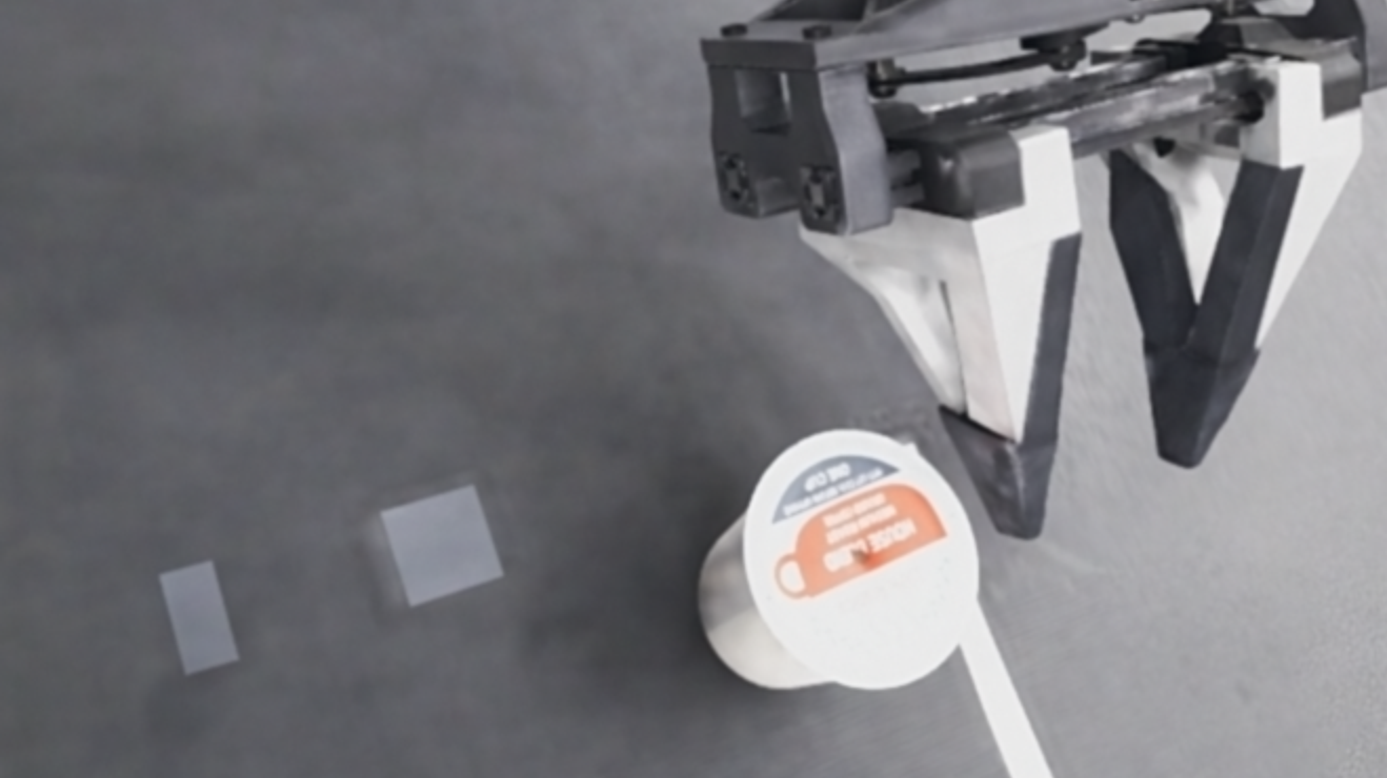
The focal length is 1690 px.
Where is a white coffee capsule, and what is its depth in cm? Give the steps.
Position in the image: (866, 583)
Edges: (705, 559), (976, 559)
Size in pixels = 976 - 705 = 271 px
Actual size ~ 5.7 cm
Distance = focal length * actual size / size in pixels = 1690 * 5.7 / 271 = 35.5 cm
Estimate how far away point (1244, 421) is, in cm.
44.4
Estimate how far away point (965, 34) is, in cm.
30.2
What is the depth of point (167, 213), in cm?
34.8
